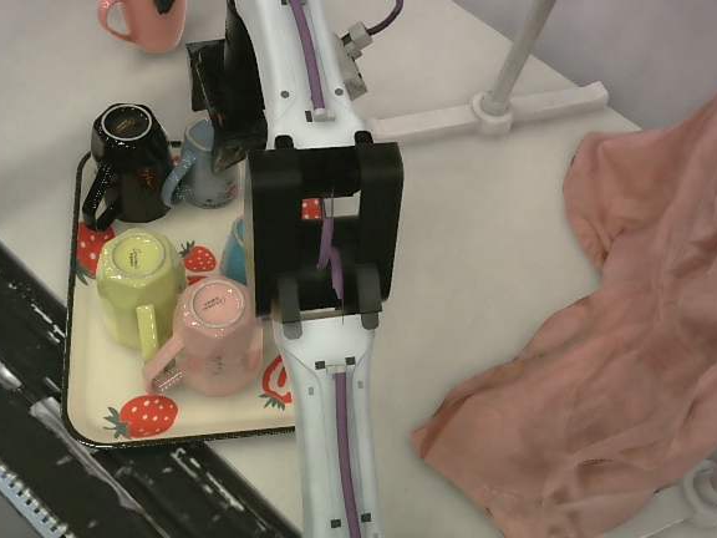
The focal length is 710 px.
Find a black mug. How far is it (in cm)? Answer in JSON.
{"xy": [126, 161], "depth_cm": 69.4}
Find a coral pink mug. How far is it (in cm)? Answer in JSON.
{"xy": [169, 28], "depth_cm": 85.9}
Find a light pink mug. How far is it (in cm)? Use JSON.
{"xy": [208, 324], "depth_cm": 59.7}
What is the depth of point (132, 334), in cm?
66.4
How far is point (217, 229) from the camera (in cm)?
78.2
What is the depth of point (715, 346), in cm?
49.7
